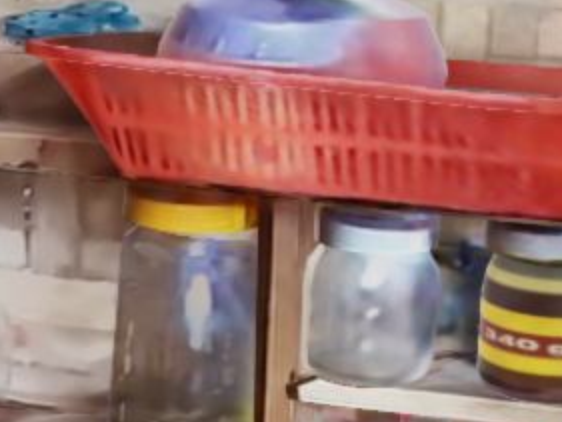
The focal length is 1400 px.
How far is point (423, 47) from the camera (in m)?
0.652
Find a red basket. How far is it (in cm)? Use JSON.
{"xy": [193, 143], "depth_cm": 63.5}
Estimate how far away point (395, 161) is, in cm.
62.3
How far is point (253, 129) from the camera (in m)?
0.626
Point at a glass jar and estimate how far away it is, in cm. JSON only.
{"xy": [345, 303], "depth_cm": 70.7}
